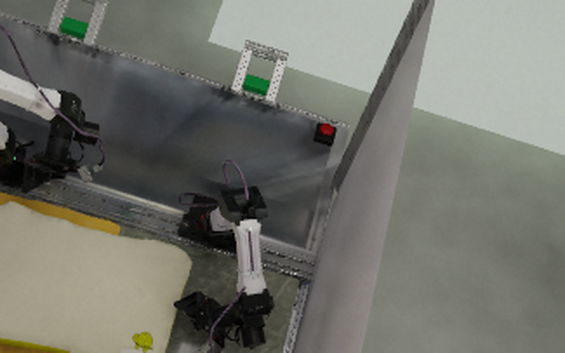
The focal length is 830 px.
Operator: How much is the distance from pixel column 105, row 87 to the cream pillow at column 21, row 303, in centimeters? No need to be exact. Number only.
Robot: 75
Operator: Roughly how far is pixel column 444, row 291 from pixel column 119, row 324 in the actual scene, in centimeters? No need to be exact. Number only.
Robot: 159
Operator: Measure the straight-line distance from pixel column 265, row 113 to pixel column 181, row 169. (in centimeters) No need to be exact. Number only.
Robot: 33
Operator: distance from camera to the cream pillow at column 21, row 303, in centimeters? No need to be exact. Number only.
Robot: 207
